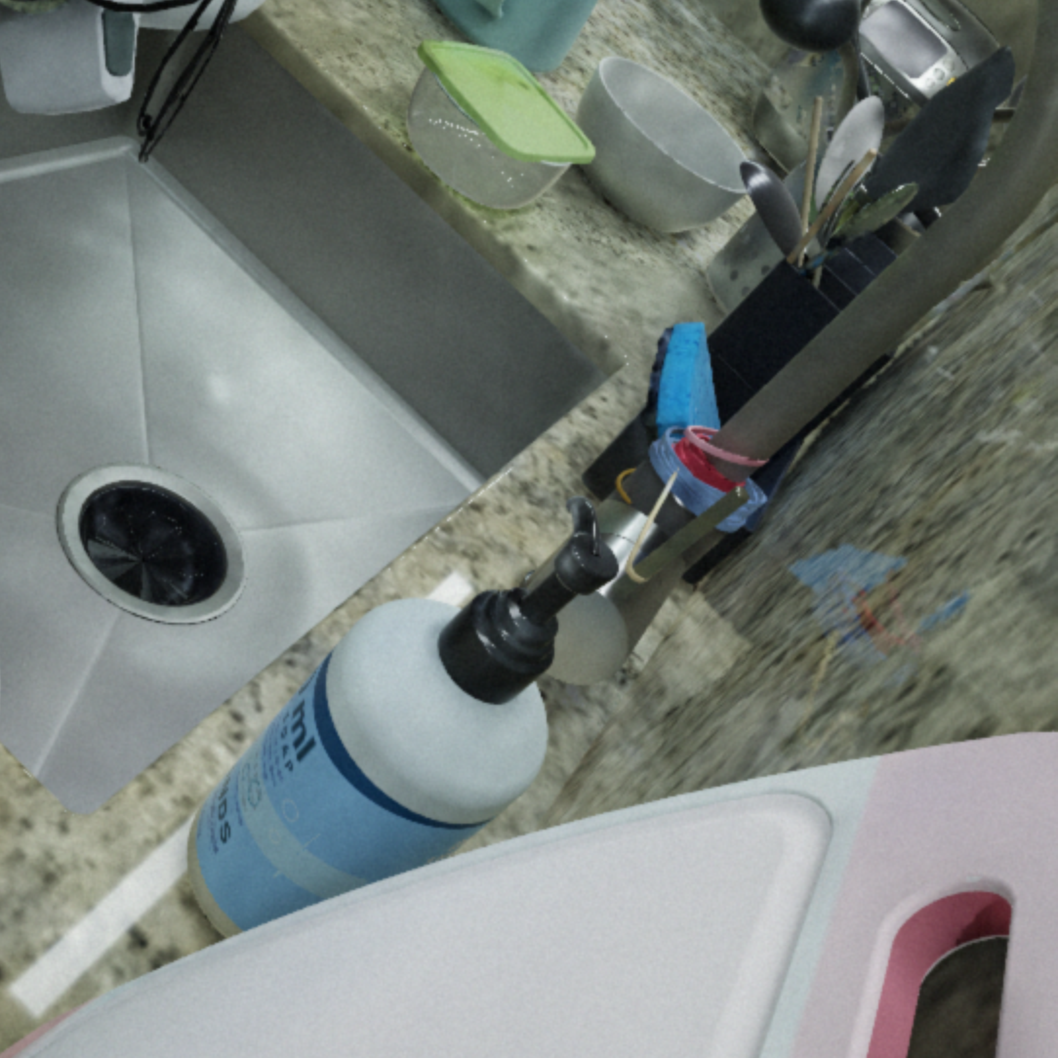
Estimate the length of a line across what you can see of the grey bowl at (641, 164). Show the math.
Physical size ≈ 14.2 cm
Edge pixels: (582, 94), (727, 210)
Apparent size = √((727 - 582)² + (210 - 94)²) = 186 px
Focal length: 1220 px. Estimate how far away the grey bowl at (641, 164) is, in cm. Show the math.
Distance = focal length × physical size / apparent size = 1220 × 14.2 / 186 = 93.1 cm
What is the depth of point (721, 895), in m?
0.171
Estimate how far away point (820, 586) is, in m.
0.411
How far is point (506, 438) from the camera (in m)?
0.859
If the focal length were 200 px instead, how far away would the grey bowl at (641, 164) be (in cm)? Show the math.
Distance = focal length × physical size / apparent size = 200 × 14.2 / 186 = 15.3 cm
